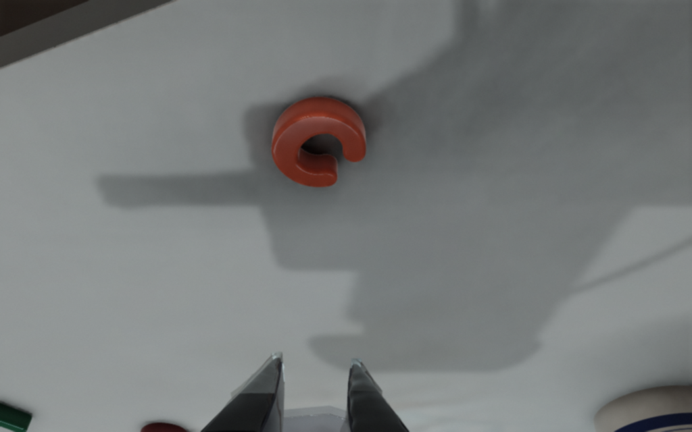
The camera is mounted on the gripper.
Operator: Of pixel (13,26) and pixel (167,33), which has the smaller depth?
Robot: Pixel (167,33).
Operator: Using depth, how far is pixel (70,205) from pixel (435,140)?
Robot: Approx. 10.4cm.
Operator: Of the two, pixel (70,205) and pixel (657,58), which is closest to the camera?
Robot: Pixel (657,58).
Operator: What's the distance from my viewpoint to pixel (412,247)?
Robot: Approx. 17.0cm.
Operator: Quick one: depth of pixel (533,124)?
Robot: Approx. 13.8cm.
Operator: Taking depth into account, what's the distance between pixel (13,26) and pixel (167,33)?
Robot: Approx. 97.0cm.
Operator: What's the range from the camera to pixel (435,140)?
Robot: Approx. 14.1cm.
